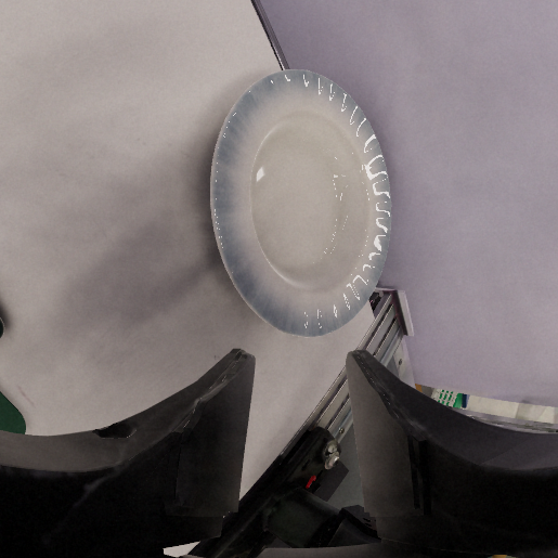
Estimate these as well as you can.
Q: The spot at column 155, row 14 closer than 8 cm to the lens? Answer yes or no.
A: No.
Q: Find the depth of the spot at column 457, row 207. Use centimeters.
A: 27.7 cm.
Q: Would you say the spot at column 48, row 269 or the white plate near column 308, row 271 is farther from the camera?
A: The white plate near column 308, row 271.
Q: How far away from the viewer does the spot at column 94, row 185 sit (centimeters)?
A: 14.6 cm.
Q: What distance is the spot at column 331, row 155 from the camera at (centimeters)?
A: 26.4 cm.
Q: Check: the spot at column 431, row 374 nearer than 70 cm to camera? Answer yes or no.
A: Yes.
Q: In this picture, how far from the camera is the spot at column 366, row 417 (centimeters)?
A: 9.0 cm.
